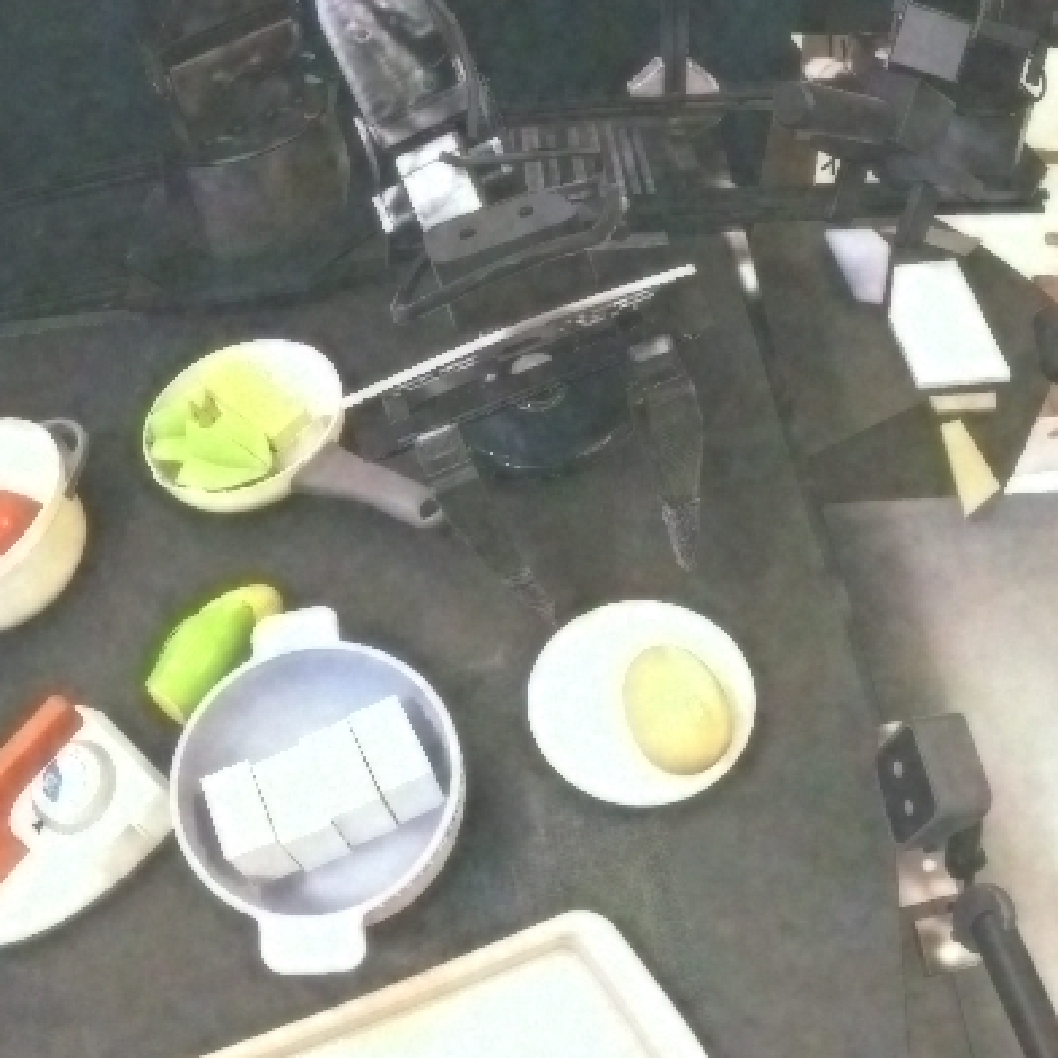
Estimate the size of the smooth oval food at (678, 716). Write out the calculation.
Actual span ≈ 5.6 cm
Opposite edges: (645, 649), (705, 769)
Apparent span = √((705 - 645)² + (769 - 649)²) = 134 px
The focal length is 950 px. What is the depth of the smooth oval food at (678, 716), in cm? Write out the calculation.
Distance = focal length · actual span / apparent span = 950 · 5.6 / 134 = 39.7 cm
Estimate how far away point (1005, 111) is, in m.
0.595
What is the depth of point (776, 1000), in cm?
33.0
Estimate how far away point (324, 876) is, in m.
0.353
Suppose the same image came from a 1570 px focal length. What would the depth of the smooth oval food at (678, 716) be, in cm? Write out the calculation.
Distance = focal length · actual span / apparent span = 1570 · 5.6 / 134 = 65.6 cm
